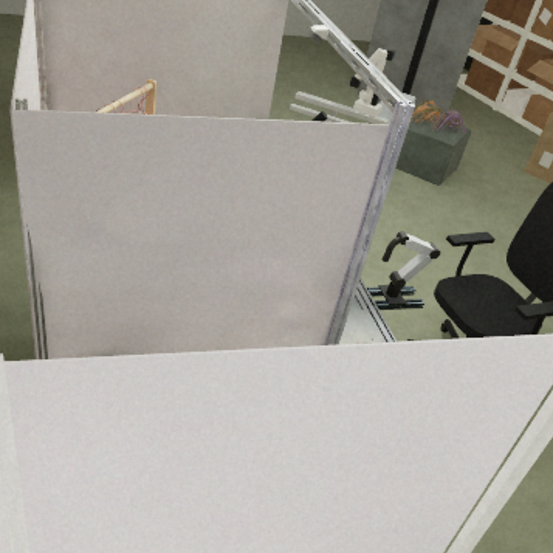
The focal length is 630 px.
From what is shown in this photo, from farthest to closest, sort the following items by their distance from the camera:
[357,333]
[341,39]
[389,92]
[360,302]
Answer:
[360,302] > [357,333] > [341,39] > [389,92]

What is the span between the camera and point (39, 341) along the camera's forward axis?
2.030 m

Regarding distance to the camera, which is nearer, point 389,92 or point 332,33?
point 389,92

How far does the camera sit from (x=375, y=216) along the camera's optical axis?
6.541 ft

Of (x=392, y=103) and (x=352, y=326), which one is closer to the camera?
(x=392, y=103)

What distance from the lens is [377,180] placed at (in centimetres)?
192.4

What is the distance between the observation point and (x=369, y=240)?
6.719 ft

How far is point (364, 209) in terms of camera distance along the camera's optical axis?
2.008 metres

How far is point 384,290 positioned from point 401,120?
1.094 metres

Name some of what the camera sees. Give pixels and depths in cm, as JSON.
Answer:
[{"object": "wooden clothes rack", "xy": [126, 99], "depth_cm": 255.8}]

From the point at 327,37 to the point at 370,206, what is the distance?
704 millimetres

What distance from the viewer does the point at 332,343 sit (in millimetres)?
2309

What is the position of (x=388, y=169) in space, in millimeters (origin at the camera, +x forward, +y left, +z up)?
(1909, -329, 315)

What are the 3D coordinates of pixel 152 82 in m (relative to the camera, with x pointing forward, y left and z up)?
(2.713, 0.530, 0.826)

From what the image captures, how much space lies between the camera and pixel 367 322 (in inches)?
101.46

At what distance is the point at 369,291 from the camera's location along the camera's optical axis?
2765 millimetres
